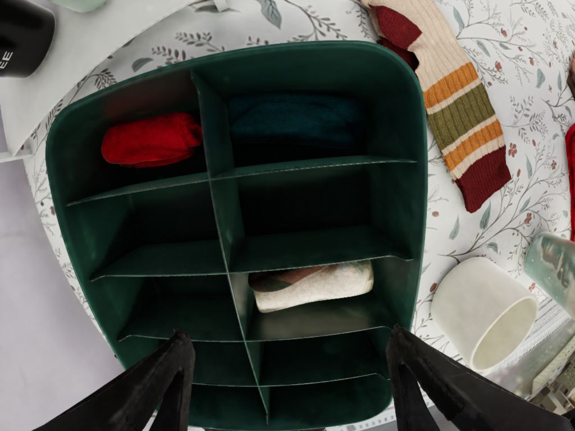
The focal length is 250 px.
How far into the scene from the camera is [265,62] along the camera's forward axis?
11.9 centimetres

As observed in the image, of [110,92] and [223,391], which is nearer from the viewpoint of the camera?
[110,92]

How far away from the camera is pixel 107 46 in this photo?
0.456 ft

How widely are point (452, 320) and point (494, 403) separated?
20.4 cm

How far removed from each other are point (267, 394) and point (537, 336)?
509mm

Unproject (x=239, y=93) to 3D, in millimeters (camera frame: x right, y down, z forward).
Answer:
(-34, -86, 163)

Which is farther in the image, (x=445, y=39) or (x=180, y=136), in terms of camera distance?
(x=445, y=39)

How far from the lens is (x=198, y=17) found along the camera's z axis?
16.5cm

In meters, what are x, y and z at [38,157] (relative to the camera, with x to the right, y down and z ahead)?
(-0.298, -0.069, 0.193)

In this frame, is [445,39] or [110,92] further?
[445,39]

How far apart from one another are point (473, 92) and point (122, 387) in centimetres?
30.1

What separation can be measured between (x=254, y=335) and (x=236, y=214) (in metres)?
0.094

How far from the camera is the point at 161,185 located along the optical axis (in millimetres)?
139

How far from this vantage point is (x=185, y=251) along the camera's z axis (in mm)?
194

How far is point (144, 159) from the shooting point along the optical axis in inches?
6.04

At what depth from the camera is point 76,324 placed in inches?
10.84

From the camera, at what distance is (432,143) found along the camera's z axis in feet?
0.648
